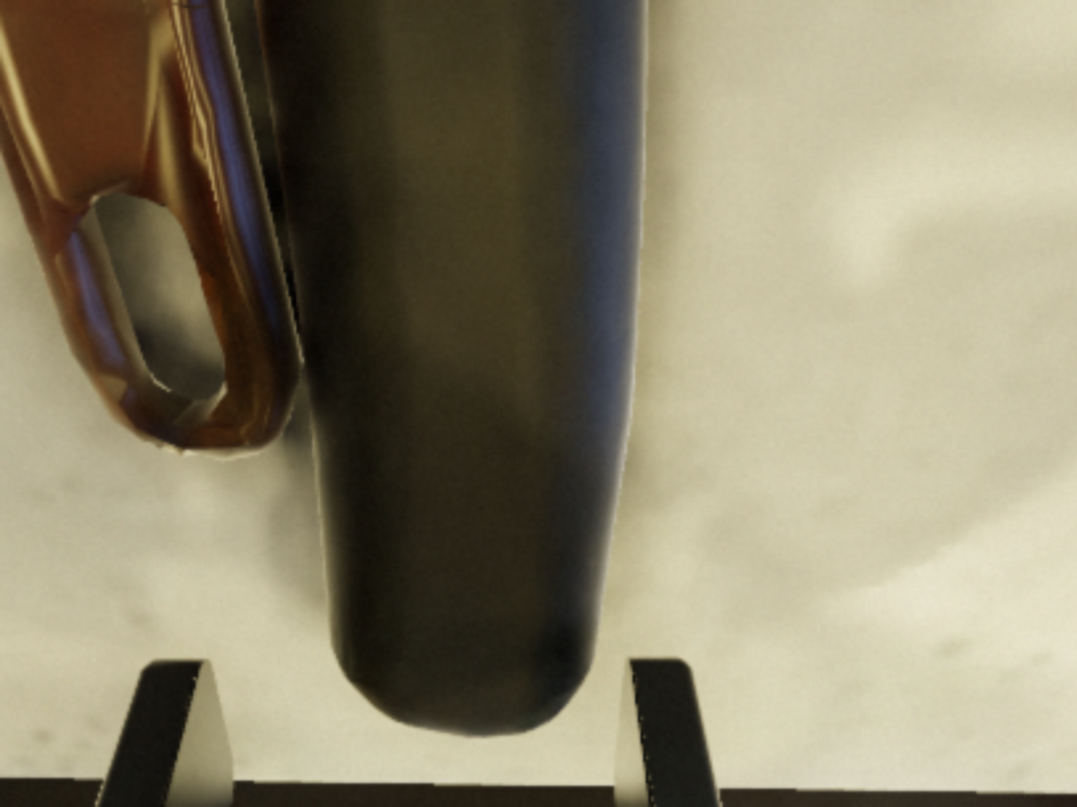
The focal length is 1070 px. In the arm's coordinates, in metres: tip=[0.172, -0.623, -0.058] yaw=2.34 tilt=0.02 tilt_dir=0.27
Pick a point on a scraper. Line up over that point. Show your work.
Scraper: at (107, 101)
Where the gripper would land: (427, 627)
Offset right in the image ≈ -0.024 m
Offset up in the image ≈ 0.063 m
Image right, in the arm's axes = (cos(yaw), sin(yaw)) = (cos(2.34), sin(2.34)) = (-0.696, 0.718)
Image up, in the arm's axes = (-sin(yaw), cos(yaw)) = (-0.718, -0.696)
Move = offset right × image right + offset up × image up = -0.024 × (-0.696, 0.718) + 0.063 × (-0.718, -0.696) = (-0.029, -0.061) m
Target = tip + move = (0.172, -0.623) + (-0.029, -0.061) = (0.143, -0.684) m
Length of the move = √((-0.029)² + (-0.061)²) = 0.068 m
Lined up before the move (within 0.02 m)? 0.068 ≥ 0.02, so no
